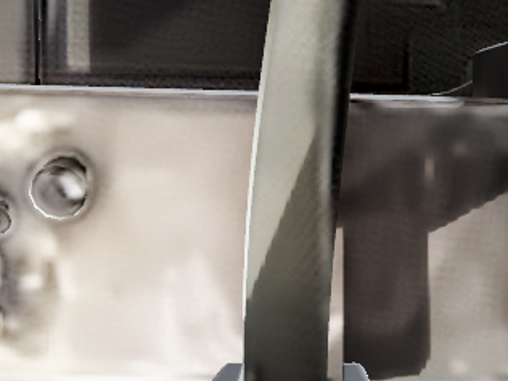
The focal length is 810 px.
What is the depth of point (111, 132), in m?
0.152
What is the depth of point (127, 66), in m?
0.245
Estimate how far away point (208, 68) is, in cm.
24.5
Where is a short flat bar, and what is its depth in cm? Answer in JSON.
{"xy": [301, 108], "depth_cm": 13.1}
